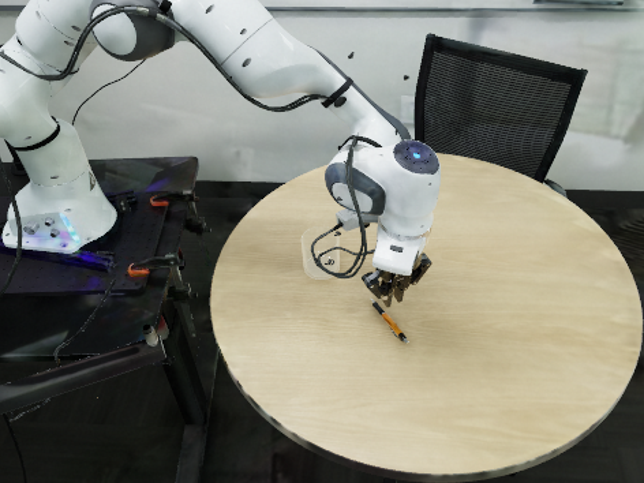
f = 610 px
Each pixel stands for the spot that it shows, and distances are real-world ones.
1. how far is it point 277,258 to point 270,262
1.9 centimeters
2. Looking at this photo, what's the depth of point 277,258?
138.1 centimeters
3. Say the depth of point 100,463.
182.9 centimeters
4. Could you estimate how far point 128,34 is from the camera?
83.1 centimeters
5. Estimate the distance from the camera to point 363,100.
97.1 centimeters
